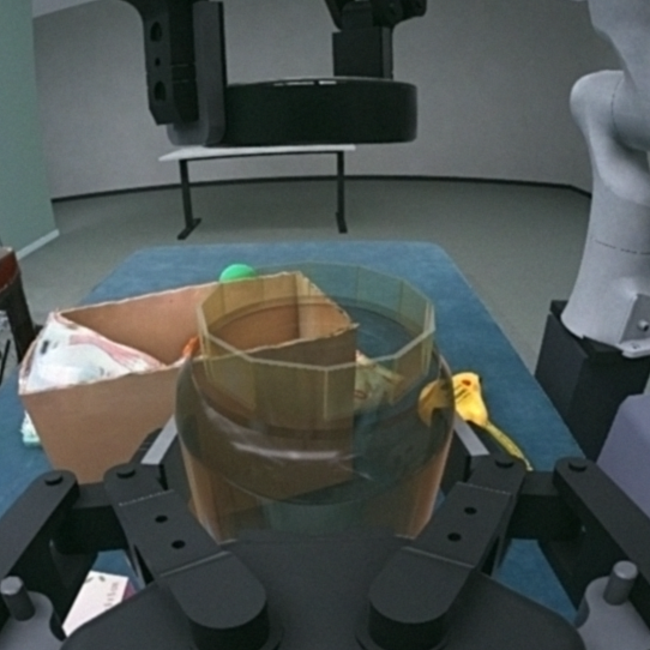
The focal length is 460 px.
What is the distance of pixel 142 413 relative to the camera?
0.281 meters

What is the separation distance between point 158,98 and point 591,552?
148 millimetres

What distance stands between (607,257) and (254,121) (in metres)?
0.604

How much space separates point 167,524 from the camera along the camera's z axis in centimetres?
7.6

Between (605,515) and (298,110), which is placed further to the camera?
(298,110)

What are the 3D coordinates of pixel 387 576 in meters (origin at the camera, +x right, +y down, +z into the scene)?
(0.009, 0.037, 0.060)

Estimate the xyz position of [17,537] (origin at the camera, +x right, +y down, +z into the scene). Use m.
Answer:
(-0.062, 0.043, 0.072)

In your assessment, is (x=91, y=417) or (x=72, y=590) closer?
(x=72, y=590)

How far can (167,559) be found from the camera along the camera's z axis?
0.066 metres

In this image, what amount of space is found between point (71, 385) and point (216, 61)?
0.755 feet

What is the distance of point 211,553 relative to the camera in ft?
0.225

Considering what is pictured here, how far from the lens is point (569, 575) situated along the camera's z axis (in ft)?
0.279

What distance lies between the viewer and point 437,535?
72 mm

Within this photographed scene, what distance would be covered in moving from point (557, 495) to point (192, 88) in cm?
13.3

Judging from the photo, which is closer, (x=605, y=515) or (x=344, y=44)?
(x=605, y=515)

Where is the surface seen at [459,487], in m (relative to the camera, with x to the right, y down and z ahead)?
(0.028, 0.033, 0.087)

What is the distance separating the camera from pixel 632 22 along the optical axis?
1.266 feet

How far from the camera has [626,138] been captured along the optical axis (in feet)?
1.593

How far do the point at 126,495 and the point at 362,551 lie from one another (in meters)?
0.054

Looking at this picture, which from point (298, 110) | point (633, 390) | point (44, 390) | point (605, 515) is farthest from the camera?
point (633, 390)

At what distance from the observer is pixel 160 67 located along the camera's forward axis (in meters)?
0.097

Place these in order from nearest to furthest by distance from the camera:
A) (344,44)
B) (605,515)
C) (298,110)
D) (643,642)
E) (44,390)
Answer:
(643,642) → (605,515) → (298,110) → (344,44) → (44,390)

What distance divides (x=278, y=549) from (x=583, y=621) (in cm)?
6.0
